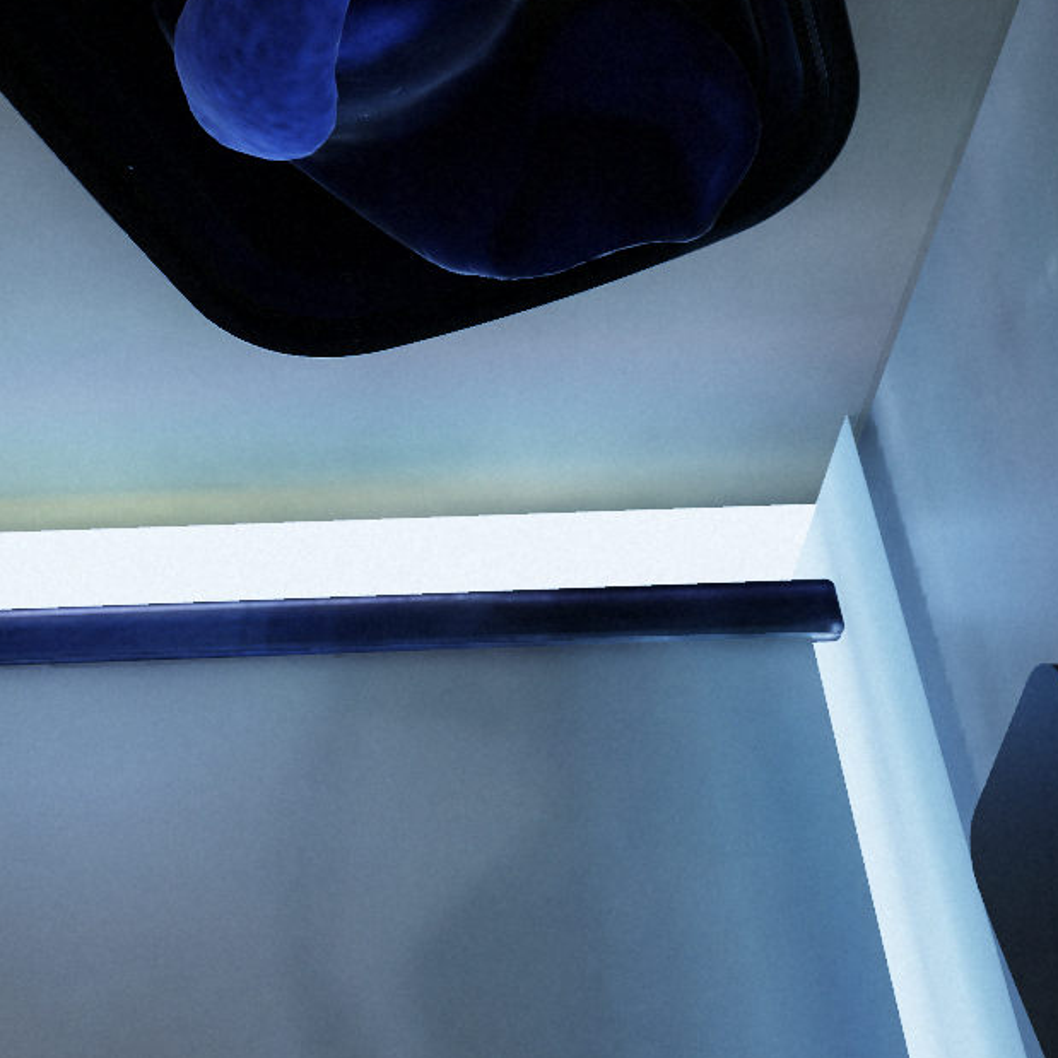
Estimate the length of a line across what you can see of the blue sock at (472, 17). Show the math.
True span ≈ 10.3 cm
Edge pixels: (157, 17), (700, 17)
Span in pixels = 700 - 157 = 543 px
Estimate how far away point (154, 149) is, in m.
0.313
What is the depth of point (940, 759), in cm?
37.3
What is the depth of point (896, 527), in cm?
41.8
